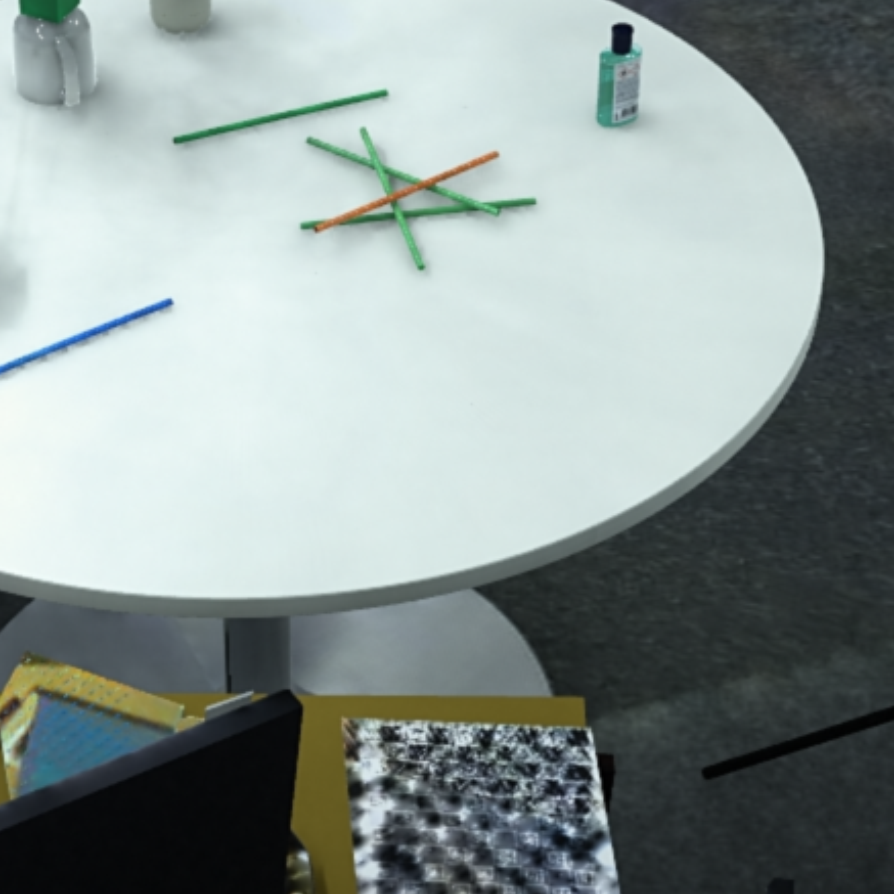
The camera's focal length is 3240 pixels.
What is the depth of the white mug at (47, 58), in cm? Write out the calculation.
Physical size: about 9.0 cm
Edges: (12, 62), (94, 53)
Size in pixels = sqrt((94 - 12)^2 + (62 - 53)^2) = 82 px
Depth = focal length * physical size / size in pixels = 3240 * 9.0 / 82 = 355.6 cm
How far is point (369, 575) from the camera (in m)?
2.94
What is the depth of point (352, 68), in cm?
361.8
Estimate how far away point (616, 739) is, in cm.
382.7
